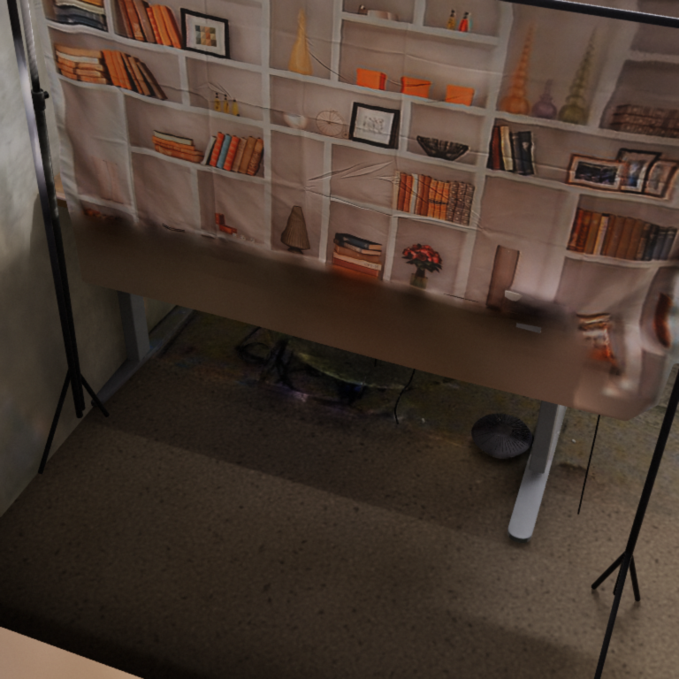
The photo places the surface at (148, 590) at a depth of 9.7 ft.
When the surface at (573, 589) and the surface at (413, 41) are compared by camera distance, the farther is the surface at (573, 589).
The estimated depth of the dark ribbed disc at pixel (492, 439) from the camera is 10.9 ft.
Out of the surface at (31, 184) and the surface at (644, 247), the one further from the camera is the surface at (31, 184).
The estimated distance from the surface at (303, 630) to the dark ribbed disc at pixel (492, 439) is 2.9 ft.
Relative to the camera, the surface at (303, 630) sits at a depth of 9.3 ft.
The distance from the camera to the surface at (233, 186) is 8.6 ft.
The distance separating the surface at (31, 184) and the surface at (148, 590) is roughly 3.8 ft.
